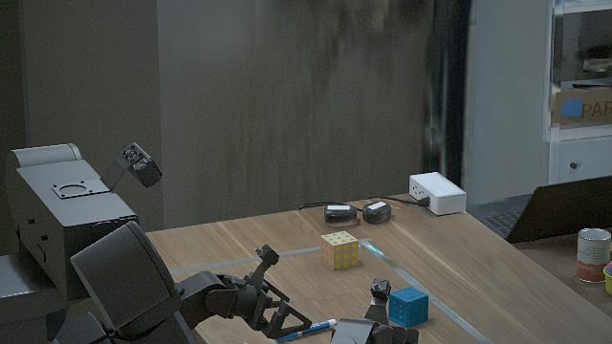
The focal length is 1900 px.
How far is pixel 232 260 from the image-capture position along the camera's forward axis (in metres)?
3.847

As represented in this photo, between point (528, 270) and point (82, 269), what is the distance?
1387 mm

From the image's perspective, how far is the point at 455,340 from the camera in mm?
3491

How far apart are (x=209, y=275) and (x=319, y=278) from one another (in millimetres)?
549

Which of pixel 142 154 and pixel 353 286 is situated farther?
pixel 353 286

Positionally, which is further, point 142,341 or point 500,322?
point 500,322

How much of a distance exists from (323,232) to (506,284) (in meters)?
0.447

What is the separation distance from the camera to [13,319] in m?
2.774

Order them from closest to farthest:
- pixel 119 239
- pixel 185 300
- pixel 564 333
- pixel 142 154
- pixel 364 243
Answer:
pixel 119 239, pixel 142 154, pixel 185 300, pixel 564 333, pixel 364 243

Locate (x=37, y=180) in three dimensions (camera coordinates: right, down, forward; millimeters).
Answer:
(-405, 12, 2877)

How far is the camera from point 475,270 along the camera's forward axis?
3792mm

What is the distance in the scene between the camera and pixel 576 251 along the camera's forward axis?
13.172 ft

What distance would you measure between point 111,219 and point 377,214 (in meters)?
1.355

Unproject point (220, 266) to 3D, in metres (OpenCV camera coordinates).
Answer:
(-0.172, 0.189, 3.820)

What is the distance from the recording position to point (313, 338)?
350.1 centimetres

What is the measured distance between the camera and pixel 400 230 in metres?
3.992

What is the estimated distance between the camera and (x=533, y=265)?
12.526ft
